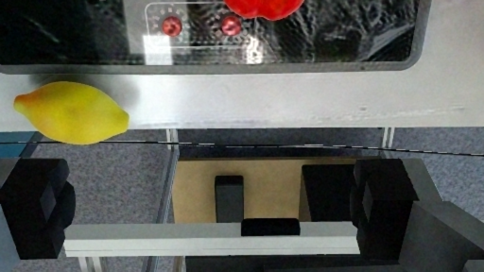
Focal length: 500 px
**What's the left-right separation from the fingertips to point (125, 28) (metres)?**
left 0.065

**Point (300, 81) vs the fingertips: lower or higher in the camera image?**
higher

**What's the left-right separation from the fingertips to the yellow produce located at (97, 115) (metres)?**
left 0.082

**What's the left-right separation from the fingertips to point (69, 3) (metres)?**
left 0.096

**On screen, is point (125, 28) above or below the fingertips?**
above

